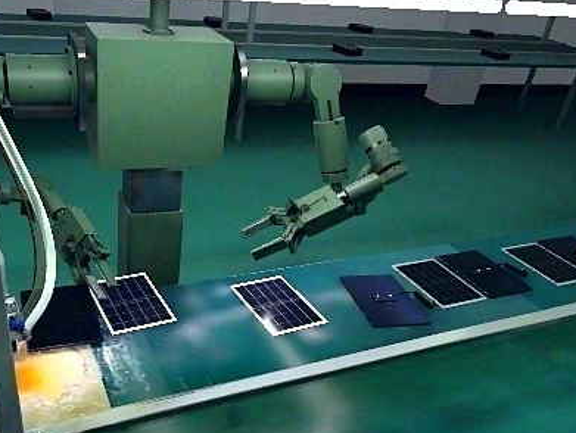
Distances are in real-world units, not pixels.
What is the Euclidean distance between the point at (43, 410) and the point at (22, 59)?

70 cm.

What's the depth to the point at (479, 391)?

124 cm.

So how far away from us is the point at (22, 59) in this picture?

115 cm.

